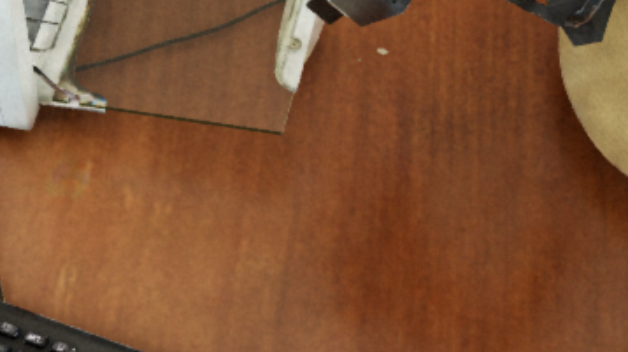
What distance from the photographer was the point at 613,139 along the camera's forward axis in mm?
1289

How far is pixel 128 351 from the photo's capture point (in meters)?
1.208

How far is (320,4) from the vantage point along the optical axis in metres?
1.241

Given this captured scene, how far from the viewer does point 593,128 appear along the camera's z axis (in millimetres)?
1304

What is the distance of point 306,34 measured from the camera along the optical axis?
4.391ft

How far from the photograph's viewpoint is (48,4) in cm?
135.9
